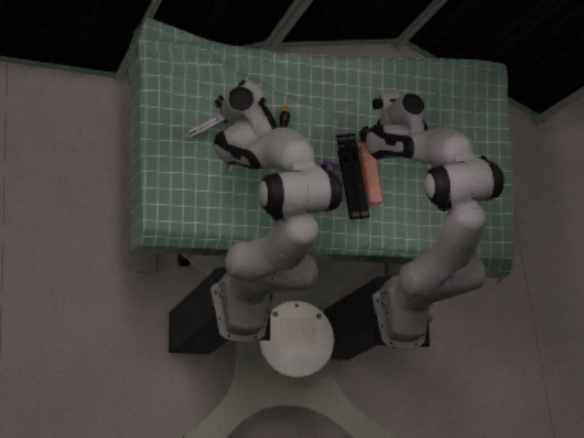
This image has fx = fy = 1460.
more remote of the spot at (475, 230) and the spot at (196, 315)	The spot at (196, 315).
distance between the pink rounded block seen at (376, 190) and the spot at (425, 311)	1.4 ft.
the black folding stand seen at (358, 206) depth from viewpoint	14.6 ft.
